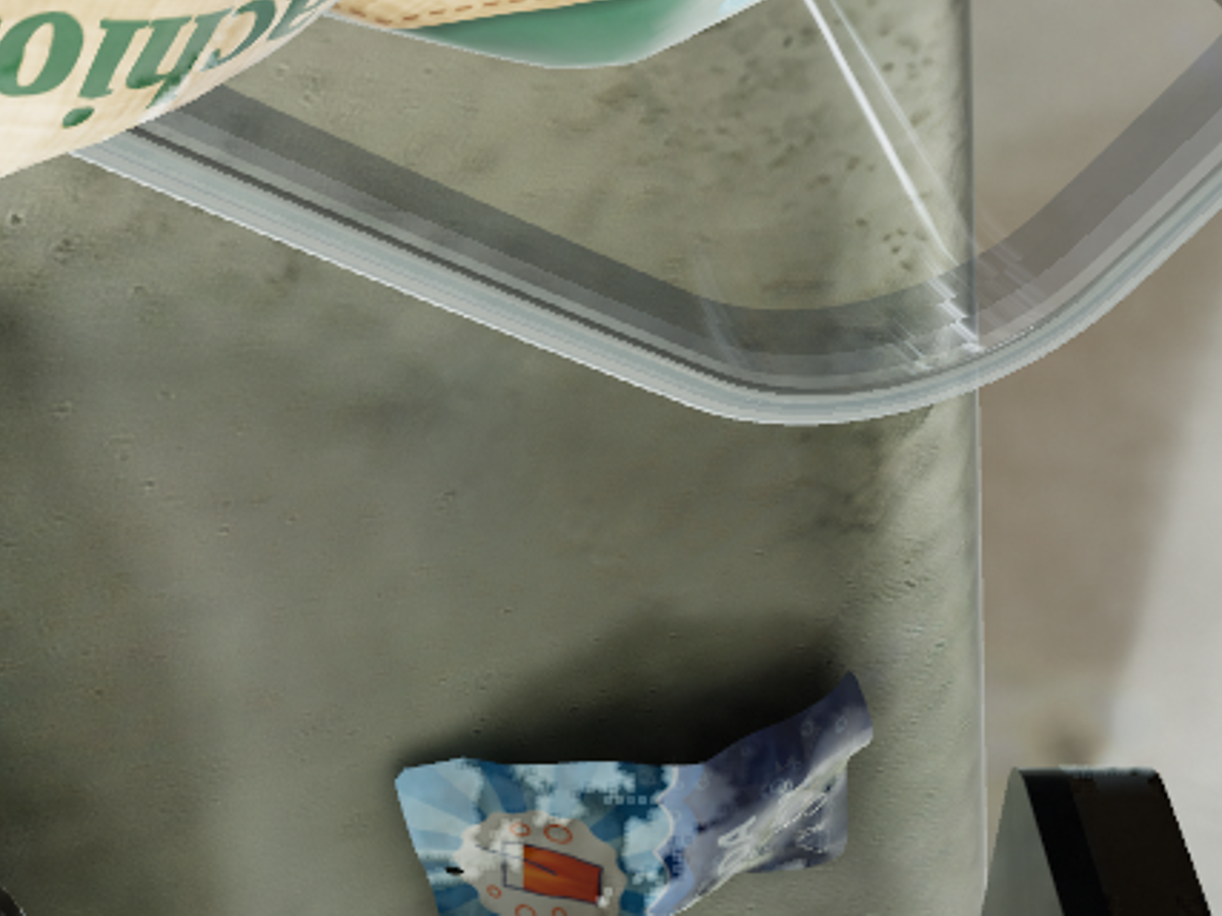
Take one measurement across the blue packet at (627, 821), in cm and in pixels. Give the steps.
True span ≈ 9.7 cm
Endpoints: (424, 867), (846, 773)
Span in the image = √((846 - 424)² + (867 - 773)²) = 432 px
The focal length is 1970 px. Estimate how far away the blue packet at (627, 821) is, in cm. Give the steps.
Depth = focal length · true span / span in the image = 1970 · 9.7 / 432 = 44.2 cm
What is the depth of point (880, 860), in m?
0.489
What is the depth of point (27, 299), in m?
0.315
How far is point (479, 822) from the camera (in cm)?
42.6
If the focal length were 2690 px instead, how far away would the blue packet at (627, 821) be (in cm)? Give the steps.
Depth = focal length · true span / span in the image = 2690 · 9.7 / 432 = 60.4 cm
